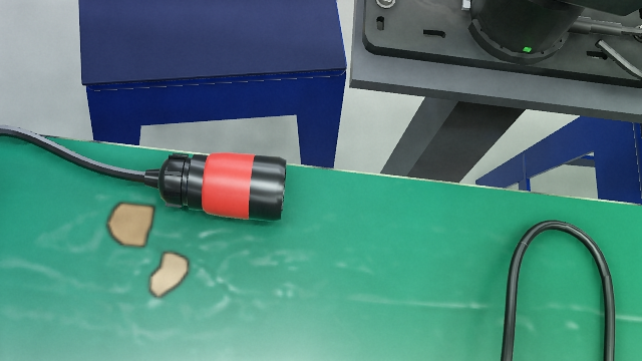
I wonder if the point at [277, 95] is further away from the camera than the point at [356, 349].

Yep.

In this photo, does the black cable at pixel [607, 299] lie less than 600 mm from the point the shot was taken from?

Yep.

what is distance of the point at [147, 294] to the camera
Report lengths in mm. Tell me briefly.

412 mm.

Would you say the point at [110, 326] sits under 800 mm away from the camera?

Yep.

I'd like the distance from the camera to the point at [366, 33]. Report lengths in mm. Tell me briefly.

About 472 mm.

